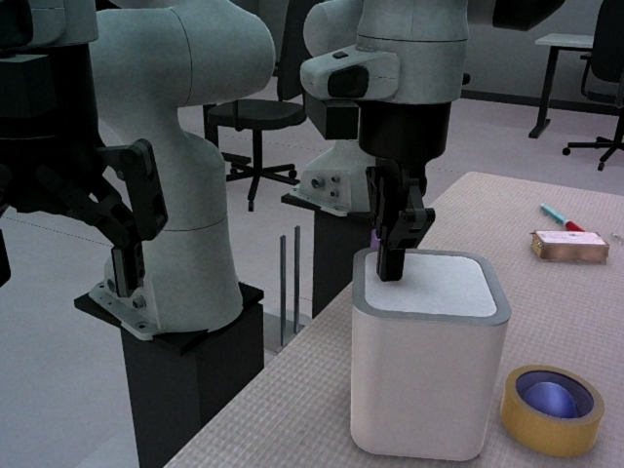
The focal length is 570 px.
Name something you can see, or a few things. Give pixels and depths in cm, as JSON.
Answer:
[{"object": "white bin", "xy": [448, 300], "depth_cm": 51.6}, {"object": "yellow tape roll", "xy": [560, 434], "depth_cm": 55.6}]

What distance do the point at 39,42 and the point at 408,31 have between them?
0.822 feet

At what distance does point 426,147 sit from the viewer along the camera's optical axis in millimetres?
462

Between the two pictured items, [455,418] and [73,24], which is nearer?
[73,24]

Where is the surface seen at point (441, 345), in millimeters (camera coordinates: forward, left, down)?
(496, -112, 97)

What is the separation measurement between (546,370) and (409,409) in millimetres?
195

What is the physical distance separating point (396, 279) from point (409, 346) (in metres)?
0.07

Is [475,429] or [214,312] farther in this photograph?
[214,312]

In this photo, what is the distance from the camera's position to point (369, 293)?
1.716ft

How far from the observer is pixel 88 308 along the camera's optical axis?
0.78 metres

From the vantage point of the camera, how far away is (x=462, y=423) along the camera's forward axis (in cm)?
53.1

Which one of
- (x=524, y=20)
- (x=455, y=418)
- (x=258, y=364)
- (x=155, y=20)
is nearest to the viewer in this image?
(x=524, y=20)

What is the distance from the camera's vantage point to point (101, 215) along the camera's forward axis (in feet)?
1.15

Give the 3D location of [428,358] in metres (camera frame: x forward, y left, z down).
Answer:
(0.503, -0.102, 0.109)

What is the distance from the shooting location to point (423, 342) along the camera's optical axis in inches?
19.55

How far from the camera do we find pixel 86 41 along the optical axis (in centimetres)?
31.7

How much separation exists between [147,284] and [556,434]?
492 millimetres

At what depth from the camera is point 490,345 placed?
1.621 feet
